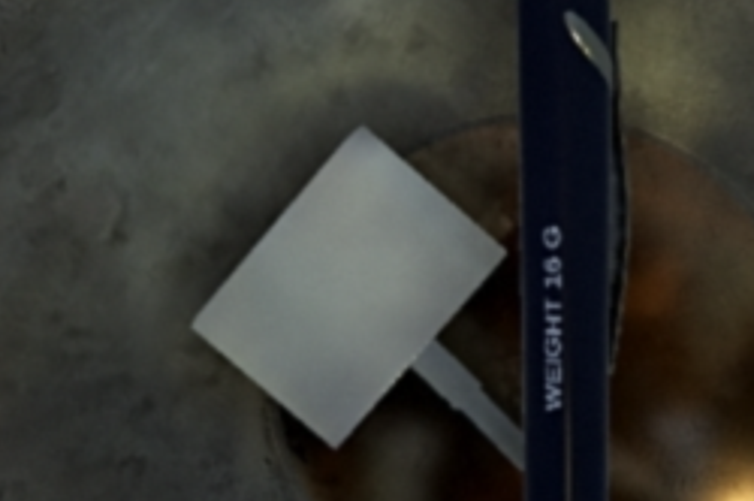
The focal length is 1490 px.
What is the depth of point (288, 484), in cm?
22.5
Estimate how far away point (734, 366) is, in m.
0.222
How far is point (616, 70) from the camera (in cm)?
18.5
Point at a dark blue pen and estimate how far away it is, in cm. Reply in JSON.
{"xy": [571, 306], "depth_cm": 18.7}
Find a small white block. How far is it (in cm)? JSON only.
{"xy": [339, 291], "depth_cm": 20.3}
